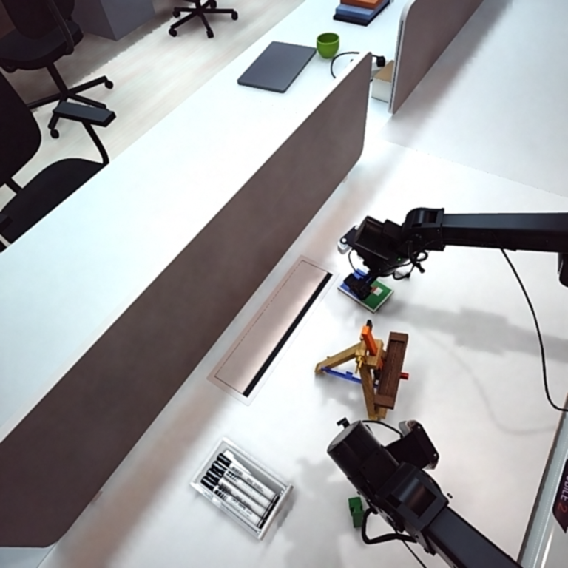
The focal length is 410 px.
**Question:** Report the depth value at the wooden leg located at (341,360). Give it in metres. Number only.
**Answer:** 0.791

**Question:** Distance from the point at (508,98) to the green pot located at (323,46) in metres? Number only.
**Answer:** 0.679

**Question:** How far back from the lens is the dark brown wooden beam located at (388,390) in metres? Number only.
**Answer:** 0.746

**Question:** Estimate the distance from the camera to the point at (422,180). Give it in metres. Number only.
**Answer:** 1.192

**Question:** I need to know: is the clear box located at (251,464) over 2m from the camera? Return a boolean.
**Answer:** False

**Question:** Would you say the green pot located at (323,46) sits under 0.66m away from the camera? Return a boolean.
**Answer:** False

